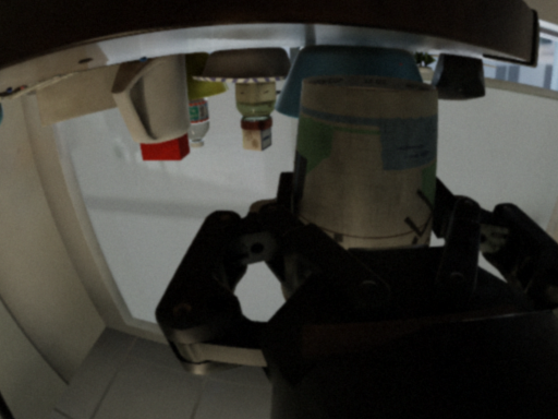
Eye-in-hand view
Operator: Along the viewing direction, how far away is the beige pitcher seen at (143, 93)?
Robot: roughly 30.7 cm
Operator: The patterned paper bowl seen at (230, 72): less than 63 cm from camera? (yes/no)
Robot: yes
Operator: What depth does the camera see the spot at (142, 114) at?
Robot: roughly 31.9 cm
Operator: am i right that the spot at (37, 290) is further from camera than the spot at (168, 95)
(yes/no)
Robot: yes
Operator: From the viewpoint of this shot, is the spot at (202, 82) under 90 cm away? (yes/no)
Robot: yes
